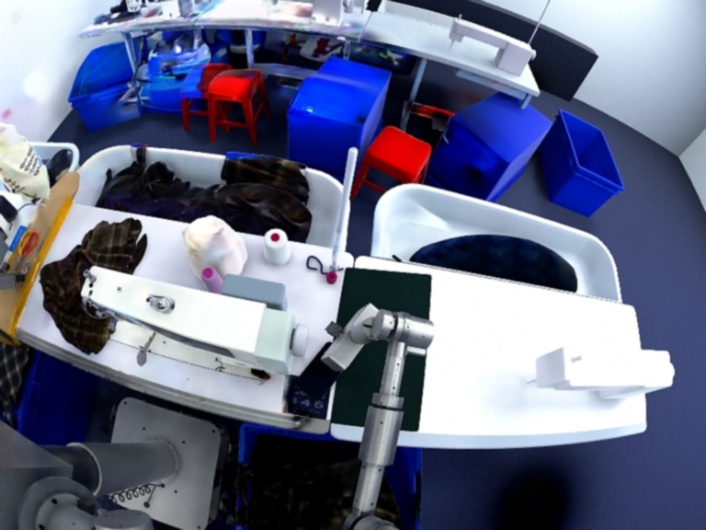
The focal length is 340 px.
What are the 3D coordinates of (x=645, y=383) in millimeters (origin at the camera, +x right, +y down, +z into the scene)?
(885, 357, 717)

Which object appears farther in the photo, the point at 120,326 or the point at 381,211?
the point at 381,211

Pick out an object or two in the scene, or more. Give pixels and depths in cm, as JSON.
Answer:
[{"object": "cream printed bag", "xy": [24, 159], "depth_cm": 73.8}, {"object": "white sewing machine", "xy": [213, 326], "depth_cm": 66.9}, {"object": "brown cardboard sheet", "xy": [9, 310], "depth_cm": 77.1}]

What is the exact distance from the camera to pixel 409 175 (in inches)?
68.72

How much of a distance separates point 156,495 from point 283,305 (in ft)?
3.521

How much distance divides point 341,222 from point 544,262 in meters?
0.897

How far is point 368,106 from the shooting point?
175.5 centimetres

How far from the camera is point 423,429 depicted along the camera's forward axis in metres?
0.832

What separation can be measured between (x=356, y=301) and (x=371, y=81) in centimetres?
157.8

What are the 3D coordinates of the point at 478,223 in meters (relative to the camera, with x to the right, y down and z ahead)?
(0.516, -0.172, 1.331)

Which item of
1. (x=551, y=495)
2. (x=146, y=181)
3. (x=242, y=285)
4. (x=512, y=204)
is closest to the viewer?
(x=242, y=285)

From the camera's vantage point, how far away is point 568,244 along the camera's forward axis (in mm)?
1329

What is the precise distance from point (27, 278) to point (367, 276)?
1.240 m

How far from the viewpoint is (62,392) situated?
3.567ft

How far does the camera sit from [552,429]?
85.5 centimetres

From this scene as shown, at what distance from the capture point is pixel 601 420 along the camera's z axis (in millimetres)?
875

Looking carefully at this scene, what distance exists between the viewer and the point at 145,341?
2.741 feet

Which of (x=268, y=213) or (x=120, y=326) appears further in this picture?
(x=268, y=213)
